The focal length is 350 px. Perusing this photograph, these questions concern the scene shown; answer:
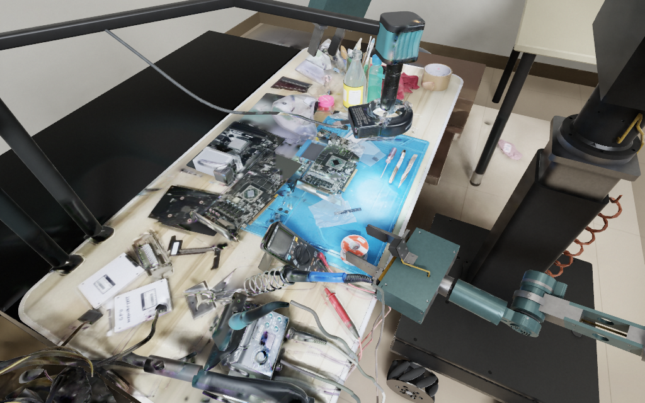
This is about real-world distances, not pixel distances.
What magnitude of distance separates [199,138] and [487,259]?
2.910ft

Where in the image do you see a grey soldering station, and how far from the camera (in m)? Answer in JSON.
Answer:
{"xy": [235, 355], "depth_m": 0.510}

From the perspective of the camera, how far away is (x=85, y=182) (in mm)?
883

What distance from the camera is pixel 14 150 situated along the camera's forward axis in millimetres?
549

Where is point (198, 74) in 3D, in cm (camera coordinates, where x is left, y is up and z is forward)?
(44.8, 45.9, 124.8)

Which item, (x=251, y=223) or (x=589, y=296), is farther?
(x=589, y=296)

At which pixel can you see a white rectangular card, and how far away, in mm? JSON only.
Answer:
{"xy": [143, 309], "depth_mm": 614}

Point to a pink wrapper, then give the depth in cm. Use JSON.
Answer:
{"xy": [509, 152], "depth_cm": 197.1}

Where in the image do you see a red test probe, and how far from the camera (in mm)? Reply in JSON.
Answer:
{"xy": [340, 312], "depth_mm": 602}

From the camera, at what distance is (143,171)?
908 mm

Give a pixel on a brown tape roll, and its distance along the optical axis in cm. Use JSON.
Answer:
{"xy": [431, 82], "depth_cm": 108.4}

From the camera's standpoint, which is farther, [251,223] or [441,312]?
[441,312]

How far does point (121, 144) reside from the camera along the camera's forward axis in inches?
38.74

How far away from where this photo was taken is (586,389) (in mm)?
957

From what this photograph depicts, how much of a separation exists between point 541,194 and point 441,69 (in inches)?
22.44

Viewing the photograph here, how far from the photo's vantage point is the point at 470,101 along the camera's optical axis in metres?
1.487

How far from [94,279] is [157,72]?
0.881 m

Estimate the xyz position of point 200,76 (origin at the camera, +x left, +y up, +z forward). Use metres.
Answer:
(0.437, 0.449, 1.239)

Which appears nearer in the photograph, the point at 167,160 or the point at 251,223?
the point at 251,223

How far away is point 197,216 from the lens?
2.396 feet

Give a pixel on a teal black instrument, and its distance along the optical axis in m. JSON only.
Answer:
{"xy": [366, 124], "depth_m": 0.620}

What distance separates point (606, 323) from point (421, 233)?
288mm

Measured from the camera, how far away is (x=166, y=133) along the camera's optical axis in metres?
1.018
